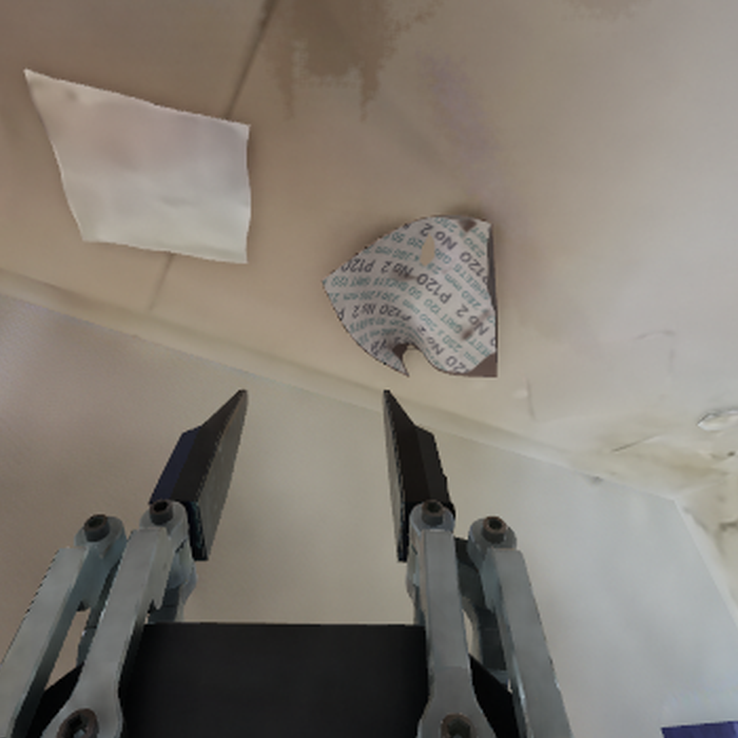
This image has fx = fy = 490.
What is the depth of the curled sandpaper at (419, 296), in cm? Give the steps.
Actual span ≈ 9.2 cm
Edges: (328, 296), (495, 296)
Apparent span = 495 − 328 = 167 px
Depth = focal length × actual span / apparent span = 490 × 9.2 / 167 = 27.0 cm
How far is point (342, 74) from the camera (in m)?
0.20
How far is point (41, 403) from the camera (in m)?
0.27
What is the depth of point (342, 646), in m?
0.08
